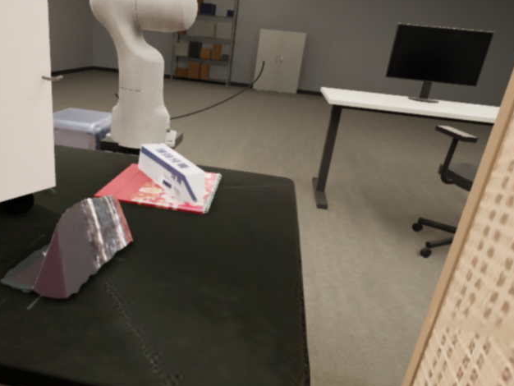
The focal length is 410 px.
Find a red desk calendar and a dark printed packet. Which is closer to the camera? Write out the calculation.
Red desk calendar: at (129, 185), depth ≈ 82.7 cm
Dark printed packet: at (77, 234), depth ≈ 52.1 cm
Depths: 52.1 < 82.7
Closer to the camera: dark printed packet
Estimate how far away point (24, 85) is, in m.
0.59
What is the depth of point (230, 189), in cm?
87.2
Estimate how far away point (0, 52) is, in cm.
55.1
